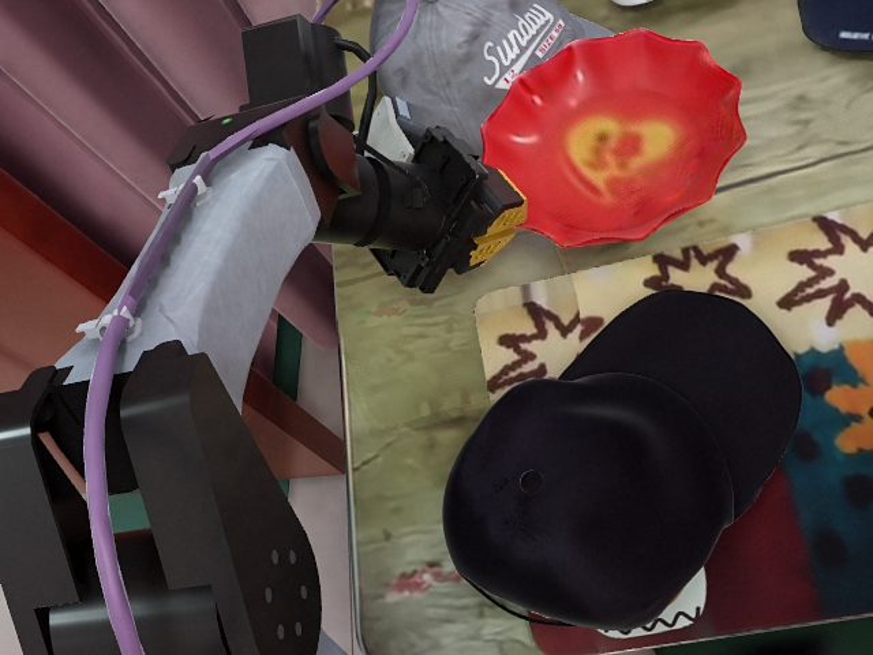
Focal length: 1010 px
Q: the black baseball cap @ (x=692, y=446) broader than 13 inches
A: no
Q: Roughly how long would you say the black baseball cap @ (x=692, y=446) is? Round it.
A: 11 inches
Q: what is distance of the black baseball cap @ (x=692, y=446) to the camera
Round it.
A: 27 inches
